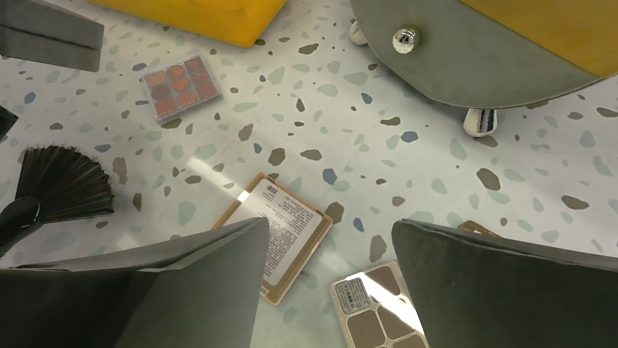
Estimate how far the square clear palette at pixel (176, 86) sits to the left or right of the gripper tips. Report lengths in mm. Answer in JSON. Count right as positive. -> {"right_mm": -138}
Give the horizontal offset in the image from the fingertips to the fan shaped makeup brush. Report lengths in mm. Answer in JSON. Use signs: + is right. -> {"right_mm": -186}
Is the spot at pixel (102, 37) positioned to the left or right of the gripper in this frame? Answer in JSON. -> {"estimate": "left"}
Check whether the spot at pixel (204, 174) lies right of the TCP. Answer in JSON. -> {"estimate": false}
